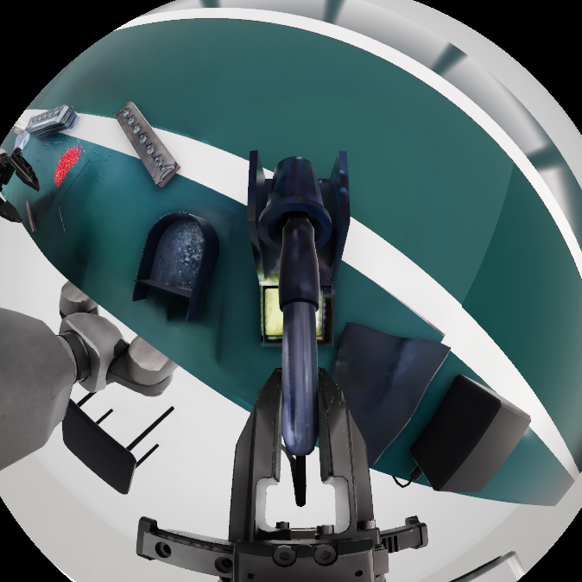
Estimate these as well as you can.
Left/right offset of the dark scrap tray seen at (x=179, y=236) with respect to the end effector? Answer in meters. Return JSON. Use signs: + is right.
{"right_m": -0.133}
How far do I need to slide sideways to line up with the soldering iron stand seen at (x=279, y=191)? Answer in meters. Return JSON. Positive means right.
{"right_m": -0.012}
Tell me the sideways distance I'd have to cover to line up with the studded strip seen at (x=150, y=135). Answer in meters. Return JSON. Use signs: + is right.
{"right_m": -0.190}
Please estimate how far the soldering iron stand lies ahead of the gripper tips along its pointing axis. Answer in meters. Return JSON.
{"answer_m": 0.087}
